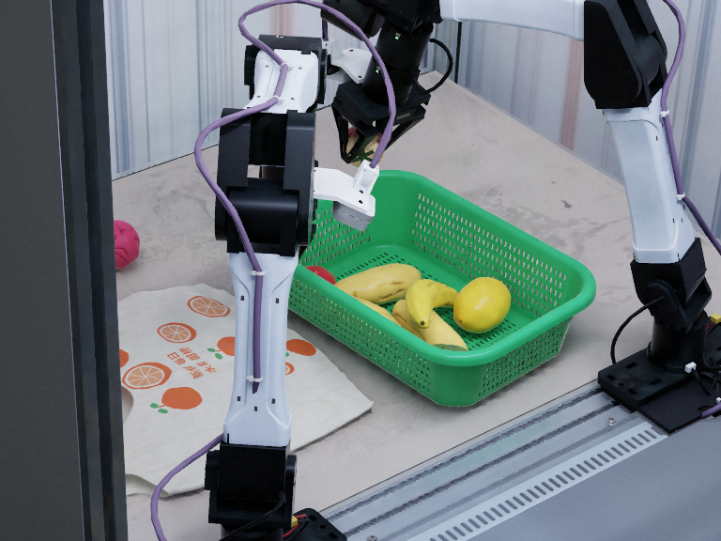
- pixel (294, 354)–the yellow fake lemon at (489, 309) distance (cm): 24
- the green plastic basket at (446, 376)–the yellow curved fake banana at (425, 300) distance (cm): 12
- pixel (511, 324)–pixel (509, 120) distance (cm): 52
